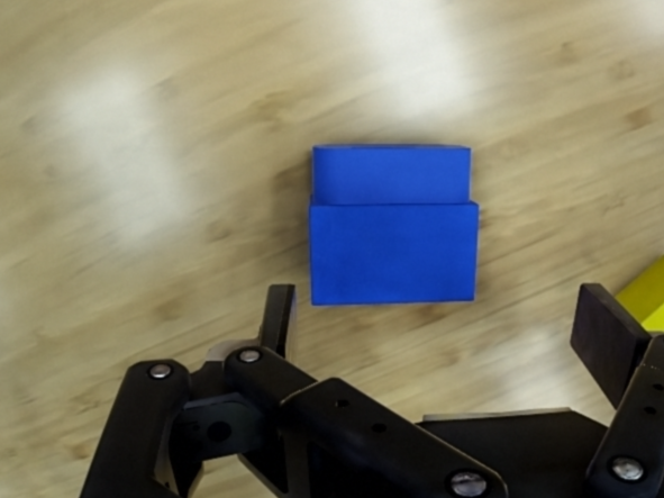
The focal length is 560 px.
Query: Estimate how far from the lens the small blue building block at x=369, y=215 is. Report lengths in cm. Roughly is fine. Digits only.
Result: 20
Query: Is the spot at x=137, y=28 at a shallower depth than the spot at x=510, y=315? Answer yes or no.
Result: Yes
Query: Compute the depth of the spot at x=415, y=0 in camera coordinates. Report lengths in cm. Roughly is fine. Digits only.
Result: 21
